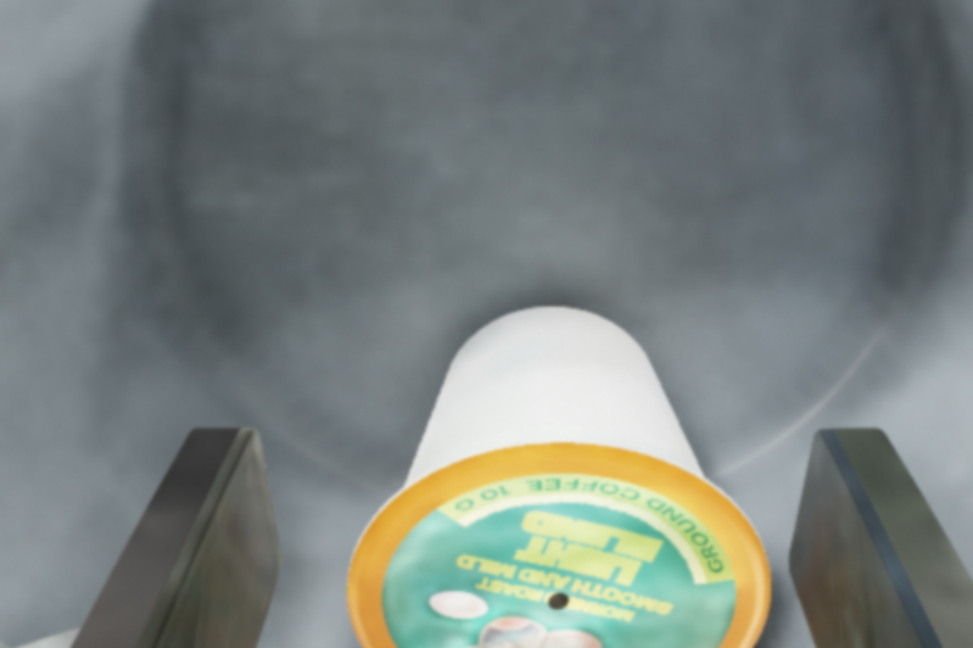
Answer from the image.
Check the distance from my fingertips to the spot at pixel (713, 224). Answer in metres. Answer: 0.047 m
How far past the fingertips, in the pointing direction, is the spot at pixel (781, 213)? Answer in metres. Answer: 0.036 m
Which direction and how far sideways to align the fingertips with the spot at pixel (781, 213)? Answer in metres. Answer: right: 0.037 m
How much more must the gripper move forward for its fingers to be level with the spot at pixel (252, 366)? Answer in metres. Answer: 0.036 m
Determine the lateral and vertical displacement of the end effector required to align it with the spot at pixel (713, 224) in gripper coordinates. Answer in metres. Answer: right: 0.027 m / up: 0.015 m
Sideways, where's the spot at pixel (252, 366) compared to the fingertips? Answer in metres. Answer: left: 0.046 m
